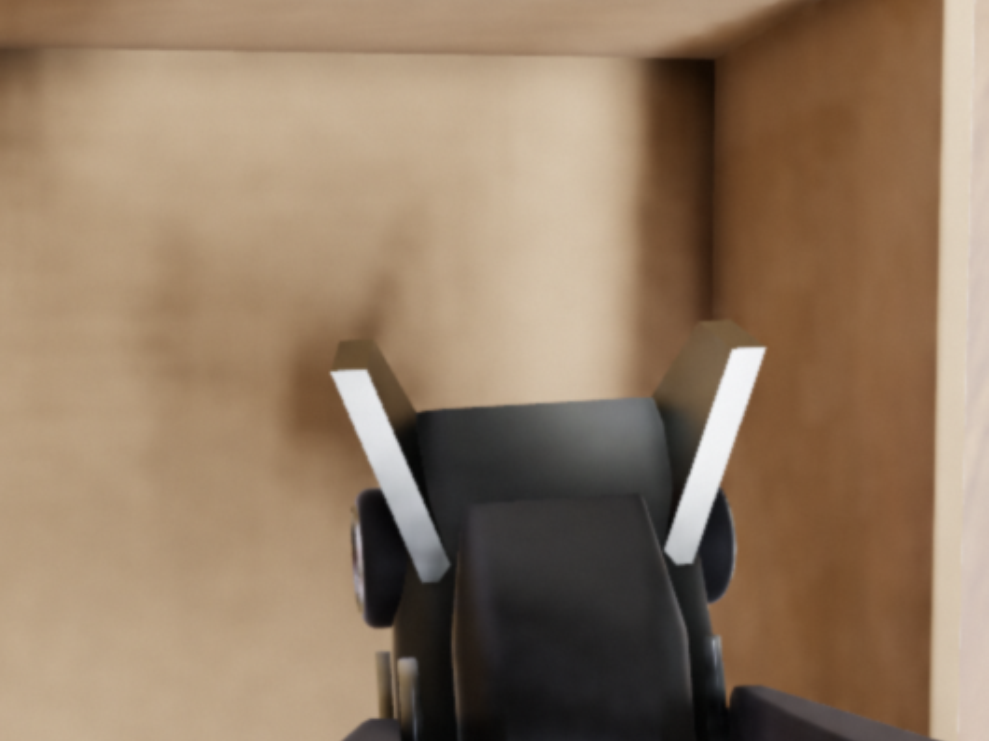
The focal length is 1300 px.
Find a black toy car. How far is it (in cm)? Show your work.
Pixel: (501, 620)
Edge pixels: (353, 570), (733, 570)
Size in the image = 733 - 353 = 380 px
Actual size ≈ 3.1 cm
Depth = focal length * actual size / size in the image = 1300 * 3.1 / 380 = 10.6 cm
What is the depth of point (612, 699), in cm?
9.6
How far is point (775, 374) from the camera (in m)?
0.159
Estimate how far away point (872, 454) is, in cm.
13.3
